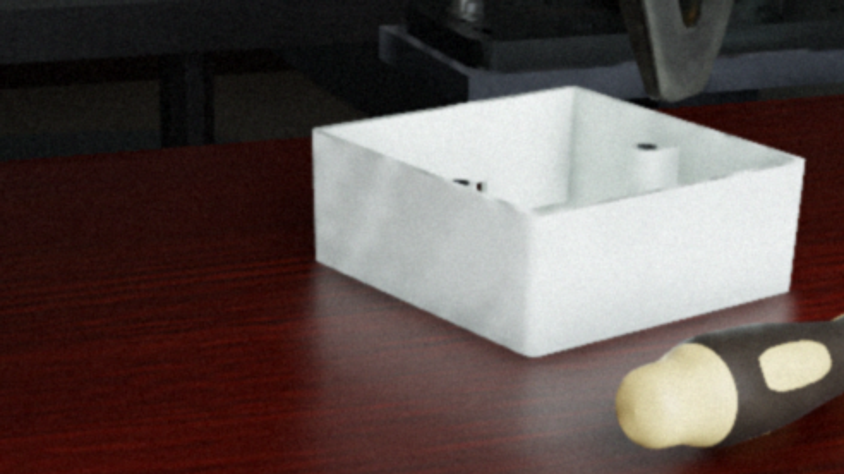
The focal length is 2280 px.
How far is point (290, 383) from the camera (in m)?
0.497
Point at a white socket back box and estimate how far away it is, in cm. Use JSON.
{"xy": [702, 212], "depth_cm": 53.9}
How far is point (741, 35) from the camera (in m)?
0.812
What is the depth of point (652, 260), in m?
0.533
